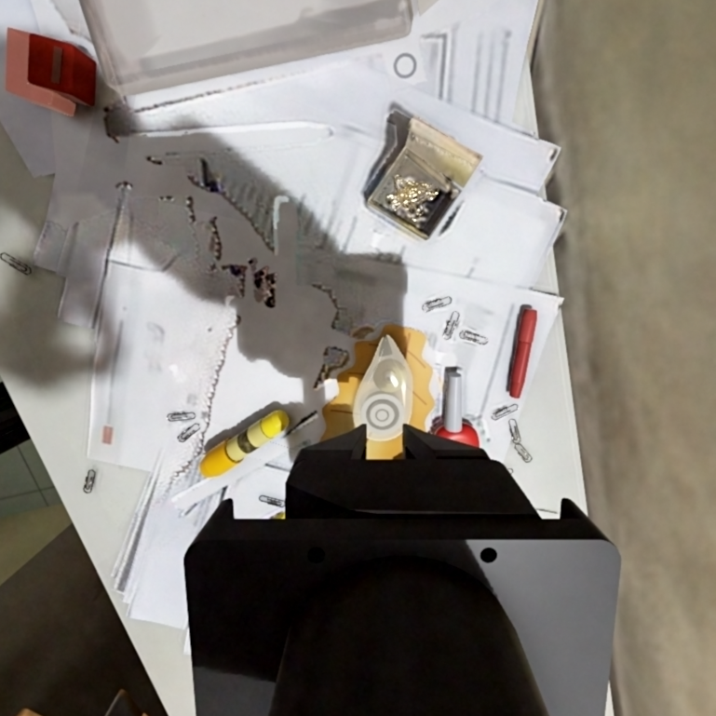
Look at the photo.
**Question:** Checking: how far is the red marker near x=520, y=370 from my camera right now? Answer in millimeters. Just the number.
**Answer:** 206

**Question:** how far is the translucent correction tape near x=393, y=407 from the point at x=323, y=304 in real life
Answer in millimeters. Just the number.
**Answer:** 92

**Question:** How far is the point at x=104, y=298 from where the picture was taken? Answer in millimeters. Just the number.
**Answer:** 213

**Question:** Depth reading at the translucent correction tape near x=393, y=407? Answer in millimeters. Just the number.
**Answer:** 217

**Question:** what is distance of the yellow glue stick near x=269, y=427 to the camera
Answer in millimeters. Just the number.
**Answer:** 224

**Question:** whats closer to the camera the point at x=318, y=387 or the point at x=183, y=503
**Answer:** point at x=318, y=387

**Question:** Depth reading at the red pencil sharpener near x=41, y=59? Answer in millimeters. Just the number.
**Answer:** 146

